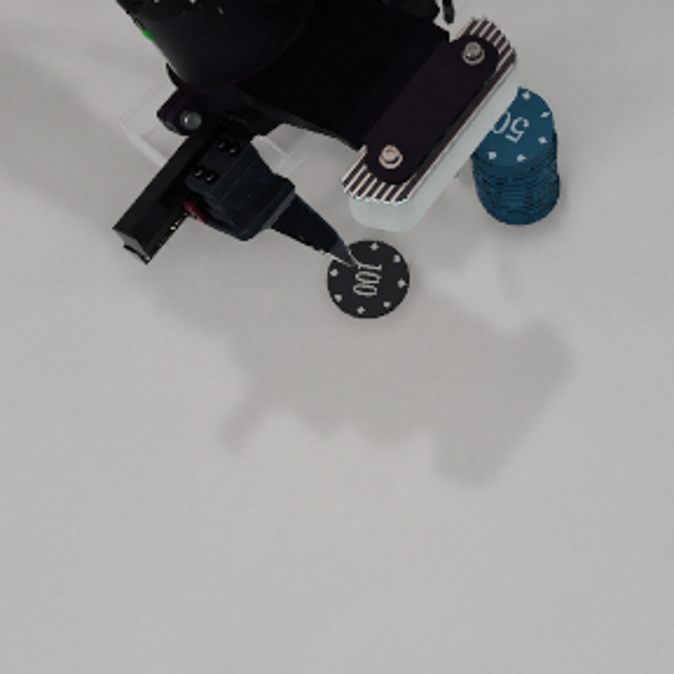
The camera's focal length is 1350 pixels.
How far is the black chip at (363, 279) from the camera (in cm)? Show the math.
Actual size ≈ 3.8 cm
Opposite edges: (328, 279), (408, 279)
Size in the image = 408 − 328 = 80 px
Distance = focal length × actual size / size in the image = 1350 × 3.8 / 80 = 64.1 cm
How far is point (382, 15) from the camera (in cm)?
45.2
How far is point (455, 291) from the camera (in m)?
0.622
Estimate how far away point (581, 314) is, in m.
0.612
